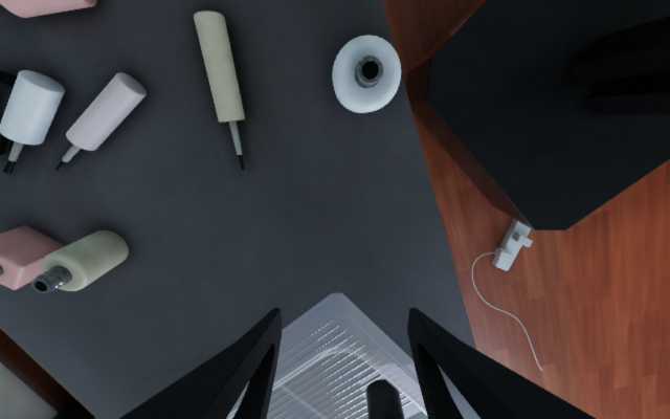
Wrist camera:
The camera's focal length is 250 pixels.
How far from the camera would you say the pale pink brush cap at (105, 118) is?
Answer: around 6.1 inches
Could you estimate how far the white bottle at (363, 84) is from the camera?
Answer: around 4.7 inches
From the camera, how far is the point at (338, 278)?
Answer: around 8.2 inches
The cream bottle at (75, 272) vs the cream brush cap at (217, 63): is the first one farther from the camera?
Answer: yes
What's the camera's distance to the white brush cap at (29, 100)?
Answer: around 5.8 inches
